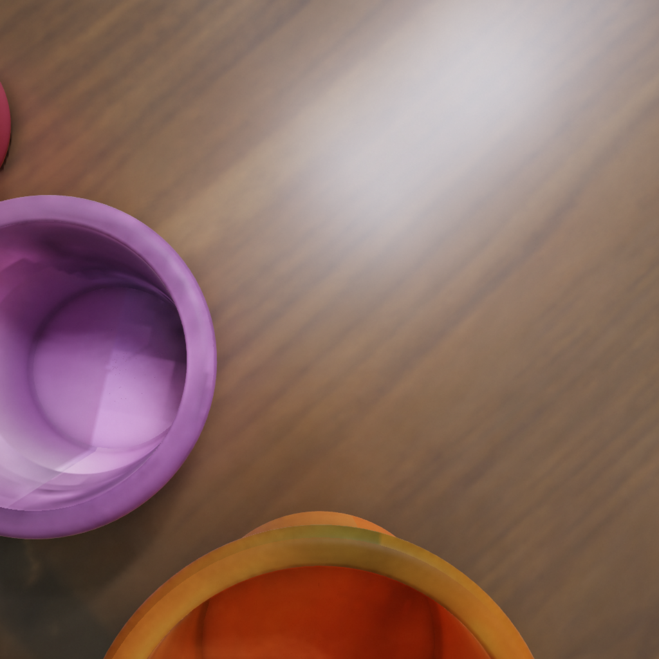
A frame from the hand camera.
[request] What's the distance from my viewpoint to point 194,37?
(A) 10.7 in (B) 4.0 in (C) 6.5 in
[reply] C
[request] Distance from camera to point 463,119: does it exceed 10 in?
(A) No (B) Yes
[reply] A
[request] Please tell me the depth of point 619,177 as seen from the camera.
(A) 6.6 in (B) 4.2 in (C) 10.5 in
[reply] A
